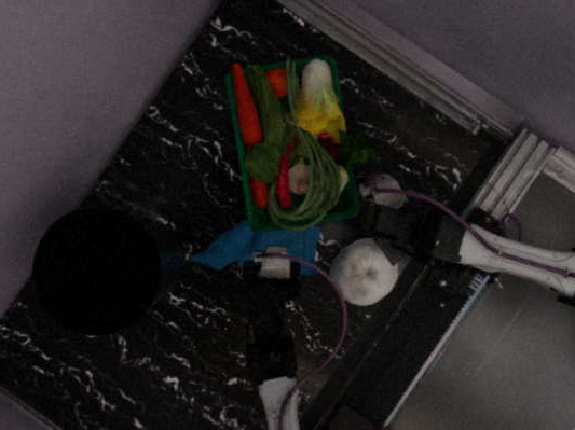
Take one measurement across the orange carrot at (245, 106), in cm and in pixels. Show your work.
Real size ≈ 17.8 cm
Edges: (237, 63), (253, 143)
Apparent size = √((253 - 237)² + (143 - 63)²) = 82 px
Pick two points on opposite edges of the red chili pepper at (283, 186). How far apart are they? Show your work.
Real size ≈ 11.0 cm
Edges: (283, 207), (284, 157)
Apparent size = √((284 - 283)² + (207 - 157)²) = 50 px
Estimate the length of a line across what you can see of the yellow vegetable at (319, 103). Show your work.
Real size ≈ 11.1 cm
Edges: (289, 112), (338, 99)
Apparent size = √((338 - 289)² + (112 - 99)²) = 51 px
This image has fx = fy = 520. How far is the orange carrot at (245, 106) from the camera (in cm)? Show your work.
Distance from the camera = focal length · real size / apparent size = 520 · 17.8 / 82 = 112.9 cm
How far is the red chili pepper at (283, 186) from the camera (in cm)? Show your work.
Distance from the camera = focal length · real size / apparent size = 520 · 11.0 / 50 = 114.4 cm
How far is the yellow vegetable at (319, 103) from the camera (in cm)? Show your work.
Distance from the camera = focal length · real size / apparent size = 520 · 11.1 / 51 = 113.2 cm
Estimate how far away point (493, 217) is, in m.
1.18
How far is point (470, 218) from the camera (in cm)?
117.9
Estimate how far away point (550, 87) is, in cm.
102.3
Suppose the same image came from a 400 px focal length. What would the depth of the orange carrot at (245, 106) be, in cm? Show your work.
Distance from the camera = focal length · real size / apparent size = 400 · 17.8 / 82 = 86.8 cm
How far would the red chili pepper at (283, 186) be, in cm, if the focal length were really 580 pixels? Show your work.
Distance from the camera = focal length · real size / apparent size = 580 · 11.0 / 50 = 127.6 cm
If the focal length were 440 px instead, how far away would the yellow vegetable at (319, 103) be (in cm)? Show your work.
Distance from the camera = focal length · real size / apparent size = 440 · 11.1 / 51 = 95.8 cm
